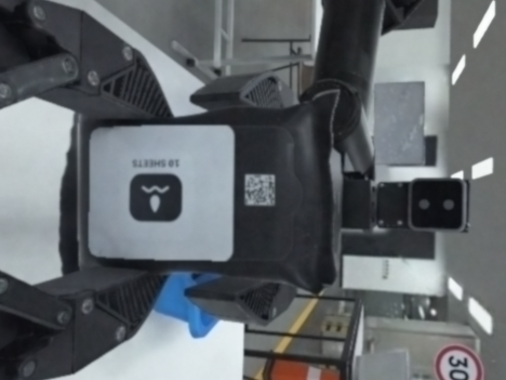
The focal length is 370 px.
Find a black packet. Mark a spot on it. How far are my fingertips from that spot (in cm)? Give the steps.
Where the fingertips would meet: at (158, 195), depth ≈ 19.2 cm
Black packet: at (167, 207), depth ≈ 15.0 cm
Forward = object depth - fingertip depth = 15.0 - 19.2 = -4.2 cm
Right of the fingertips ≈ 2.0 cm
Down from the fingertips ≈ 0.5 cm
Straight-line distance = √(forward² + right² + down²) = √((-4.2)² + 2.0² + 0.5²) = 4.7 cm
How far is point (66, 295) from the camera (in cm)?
11.7
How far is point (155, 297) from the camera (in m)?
0.165
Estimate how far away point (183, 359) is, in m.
0.561
